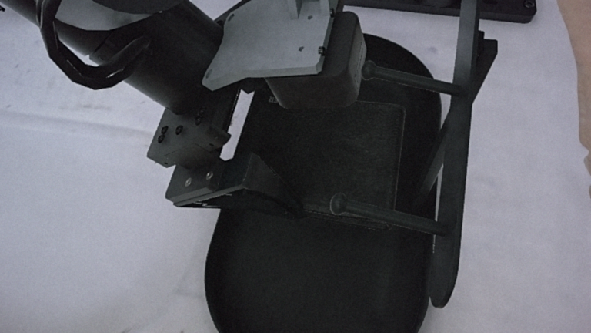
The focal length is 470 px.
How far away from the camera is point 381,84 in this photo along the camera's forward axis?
42.7cm

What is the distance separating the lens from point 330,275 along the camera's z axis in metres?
0.342

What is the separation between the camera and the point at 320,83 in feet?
0.693

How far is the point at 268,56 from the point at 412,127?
220 mm

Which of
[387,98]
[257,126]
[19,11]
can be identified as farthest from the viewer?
[387,98]

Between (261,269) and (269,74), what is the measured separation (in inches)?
7.02

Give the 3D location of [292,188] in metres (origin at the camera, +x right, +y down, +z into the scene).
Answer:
(-0.002, 0.014, 0.306)

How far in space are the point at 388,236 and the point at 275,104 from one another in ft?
0.432

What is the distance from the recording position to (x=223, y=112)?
0.237m

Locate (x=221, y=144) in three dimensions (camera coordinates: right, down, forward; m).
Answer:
(-0.038, -0.011, 0.238)

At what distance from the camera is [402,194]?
14.62 inches

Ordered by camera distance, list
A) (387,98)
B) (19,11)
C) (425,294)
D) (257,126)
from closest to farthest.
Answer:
1. (19,11)
2. (425,294)
3. (257,126)
4. (387,98)

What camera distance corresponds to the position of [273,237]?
0.358 meters

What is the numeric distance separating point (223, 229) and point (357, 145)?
12.0cm

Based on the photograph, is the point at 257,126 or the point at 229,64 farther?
the point at 257,126

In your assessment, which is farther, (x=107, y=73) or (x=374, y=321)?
(x=374, y=321)

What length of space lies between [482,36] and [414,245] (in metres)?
0.184

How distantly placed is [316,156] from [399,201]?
3.57 inches

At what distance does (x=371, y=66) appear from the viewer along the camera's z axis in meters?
0.194

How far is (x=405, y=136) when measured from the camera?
0.398 m

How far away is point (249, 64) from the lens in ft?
0.708

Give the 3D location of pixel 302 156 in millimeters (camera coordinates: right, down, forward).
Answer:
(5, -7, 319)

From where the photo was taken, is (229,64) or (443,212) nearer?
(443,212)
